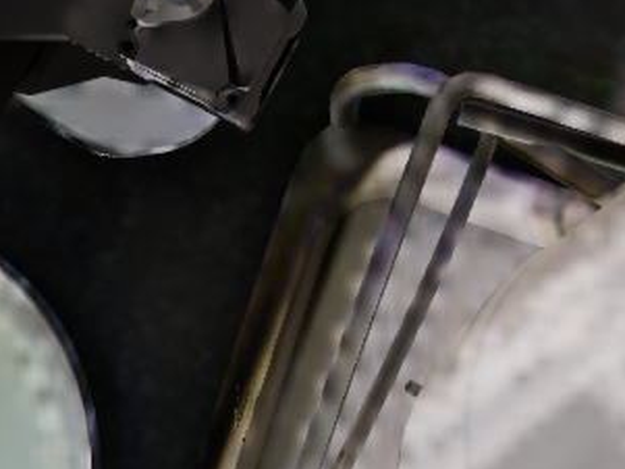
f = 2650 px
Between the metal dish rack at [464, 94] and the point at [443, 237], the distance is 3 cm.
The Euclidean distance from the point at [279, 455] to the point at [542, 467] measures 12 cm.
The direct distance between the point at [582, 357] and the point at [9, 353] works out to 17 cm.
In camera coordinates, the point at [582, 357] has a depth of 47 cm.
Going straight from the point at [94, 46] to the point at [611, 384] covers 11 cm.
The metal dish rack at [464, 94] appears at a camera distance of 56 cm.
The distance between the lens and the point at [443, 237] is 56 cm.
